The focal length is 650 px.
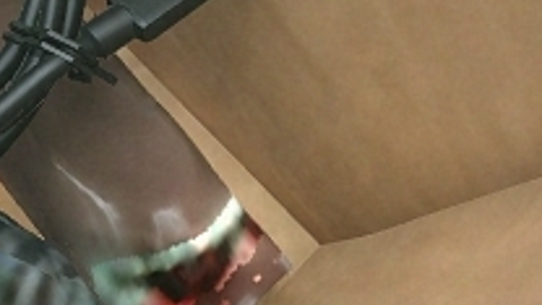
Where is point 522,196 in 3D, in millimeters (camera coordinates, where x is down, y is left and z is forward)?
(7, -42, 106)

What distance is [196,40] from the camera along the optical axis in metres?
0.166

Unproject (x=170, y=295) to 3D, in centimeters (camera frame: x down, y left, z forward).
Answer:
(2.9, 2.0, 13.1)

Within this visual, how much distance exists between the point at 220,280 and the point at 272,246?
1.5 centimetres

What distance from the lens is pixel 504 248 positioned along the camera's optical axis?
98 mm

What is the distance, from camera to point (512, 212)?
105mm

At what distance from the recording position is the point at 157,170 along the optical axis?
0.441 ft

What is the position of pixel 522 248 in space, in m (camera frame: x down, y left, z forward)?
(0.014, -0.038, 0.094)

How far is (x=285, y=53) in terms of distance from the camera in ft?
0.463

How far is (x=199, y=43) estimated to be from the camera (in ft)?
0.543

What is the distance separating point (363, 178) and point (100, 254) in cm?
5.9

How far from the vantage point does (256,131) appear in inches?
6.90

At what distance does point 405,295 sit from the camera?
11.3 cm

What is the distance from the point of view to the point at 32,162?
0.128 metres
